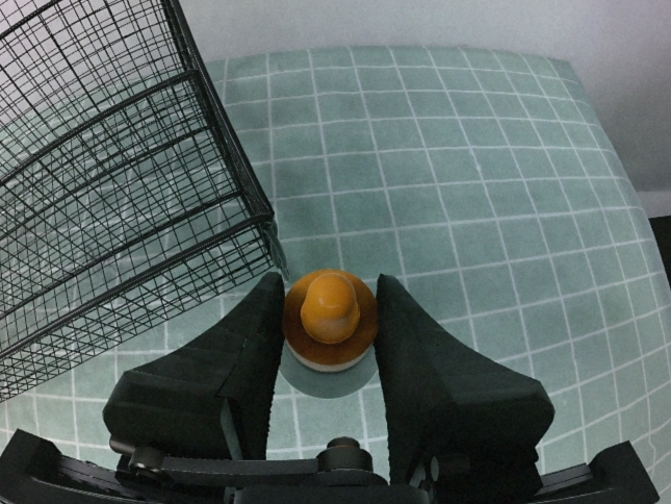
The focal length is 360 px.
How far from the spot at pixel <540, 351> is the spot at pixel <563, 151>, in millimetres? Leave out the unit.
=> 222
What's the camera depth reading for the spot at pixel <82, 381>, in millimetres? Leave out the unit.
=> 230
farther from camera: the spot at pixel <540, 351> or the spot at pixel <359, 131>?
=> spot at pixel <359, 131>
In this picture, how far from the camera is the spot at pixel <563, 151>, in millimetres? Leave out the unit.
=> 329
How much more distant than the spot at pixel <450, 311> is the spot at pixel <427, 39>, in millimetres? Leave out the unit.
=> 106
What's the depth to the spot at pixel <217, 343>, in millimetres? Leave out the unit.
=> 73
